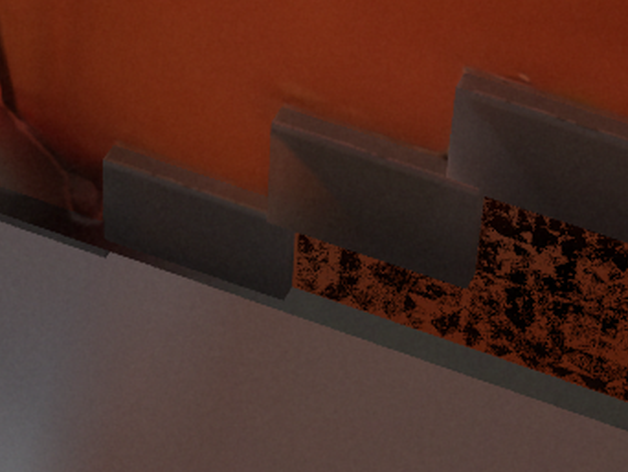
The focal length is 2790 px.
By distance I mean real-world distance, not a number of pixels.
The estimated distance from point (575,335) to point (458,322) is 0.2 m.
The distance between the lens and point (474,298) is 3.8 m.
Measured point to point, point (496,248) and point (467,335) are 0.2 m apart.
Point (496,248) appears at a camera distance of 3.7 m.
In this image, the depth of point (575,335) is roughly 3.8 m.
